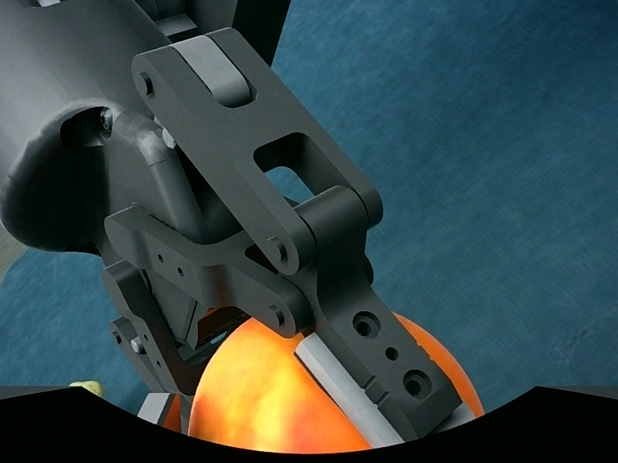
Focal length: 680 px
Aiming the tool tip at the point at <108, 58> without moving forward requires 6.5 cm to the left and 8.9 cm up.
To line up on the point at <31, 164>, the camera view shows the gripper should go up.
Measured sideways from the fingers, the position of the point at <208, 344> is 4.8 cm to the left.
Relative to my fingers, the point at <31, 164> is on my left.
